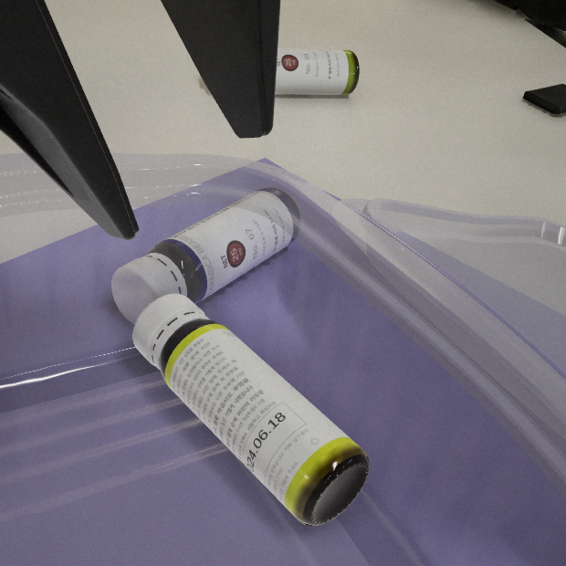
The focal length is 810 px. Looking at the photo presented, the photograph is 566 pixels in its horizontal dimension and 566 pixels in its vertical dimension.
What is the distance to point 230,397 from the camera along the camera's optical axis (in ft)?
0.69

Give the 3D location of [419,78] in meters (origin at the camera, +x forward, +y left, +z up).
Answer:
(0.495, -0.082, 0.123)

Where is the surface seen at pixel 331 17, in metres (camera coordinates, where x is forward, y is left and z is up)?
(0.568, -0.034, 0.183)

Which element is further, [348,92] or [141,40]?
[141,40]

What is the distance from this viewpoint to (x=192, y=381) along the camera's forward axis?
8.65 inches

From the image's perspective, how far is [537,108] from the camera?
0.48 metres

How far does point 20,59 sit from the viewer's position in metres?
0.11

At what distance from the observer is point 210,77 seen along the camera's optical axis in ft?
0.54

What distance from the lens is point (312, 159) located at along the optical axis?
38.7 centimetres

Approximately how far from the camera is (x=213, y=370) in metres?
0.22

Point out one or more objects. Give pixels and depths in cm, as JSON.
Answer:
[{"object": "white bottle", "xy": [305, 467], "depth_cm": 19.5}]

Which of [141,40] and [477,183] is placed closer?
[477,183]

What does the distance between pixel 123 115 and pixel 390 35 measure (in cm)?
23.5

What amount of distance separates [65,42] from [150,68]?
5.6 cm

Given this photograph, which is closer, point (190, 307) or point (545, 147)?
point (190, 307)

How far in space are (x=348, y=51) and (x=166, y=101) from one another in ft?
0.34

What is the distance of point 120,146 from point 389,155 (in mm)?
130

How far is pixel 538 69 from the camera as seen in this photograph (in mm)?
540
